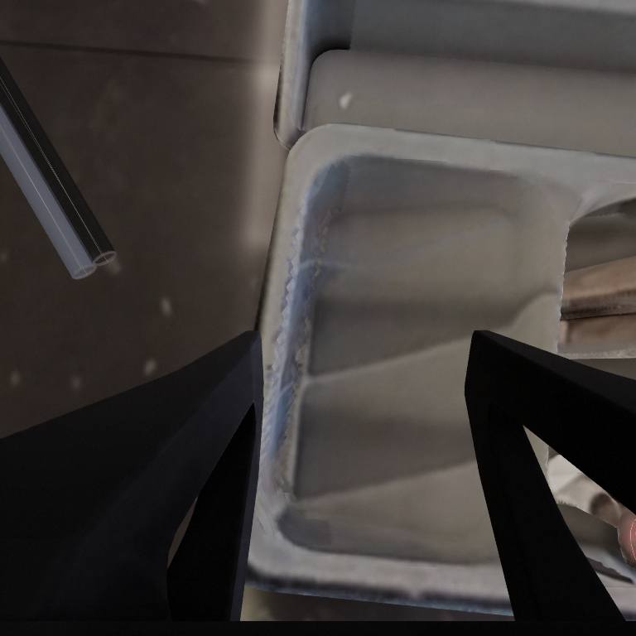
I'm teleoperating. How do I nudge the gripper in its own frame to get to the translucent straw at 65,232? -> It's 69 mm to the left, 11 mm up and 38 mm forward in the gripper's frame.
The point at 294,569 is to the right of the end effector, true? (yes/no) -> No
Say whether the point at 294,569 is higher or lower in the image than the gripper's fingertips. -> In the image, the point at 294,569 appears lower than the gripper's fingertips.
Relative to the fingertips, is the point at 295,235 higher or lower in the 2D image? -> The point at 295,235 is higher in the 2D image.
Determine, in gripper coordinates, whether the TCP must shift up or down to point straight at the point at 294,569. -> For pointing at the point at 294,569, the required vertical shift in the end effector's frame is down.
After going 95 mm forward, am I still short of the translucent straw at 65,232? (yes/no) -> No
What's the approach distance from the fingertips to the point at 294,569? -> Approximately 38 mm.
